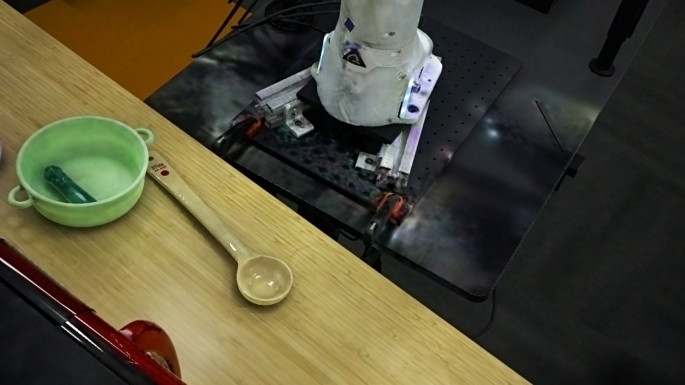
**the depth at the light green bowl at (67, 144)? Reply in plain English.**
Depth: 105.5 cm.

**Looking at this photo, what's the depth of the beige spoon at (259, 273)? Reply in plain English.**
Close to 97.4 cm.

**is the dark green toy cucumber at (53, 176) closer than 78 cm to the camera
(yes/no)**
no

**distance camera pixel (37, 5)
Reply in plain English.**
Somewhere near 258.4 cm.

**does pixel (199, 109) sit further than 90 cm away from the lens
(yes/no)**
yes

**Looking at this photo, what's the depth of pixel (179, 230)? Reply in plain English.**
It's about 100.9 cm away.

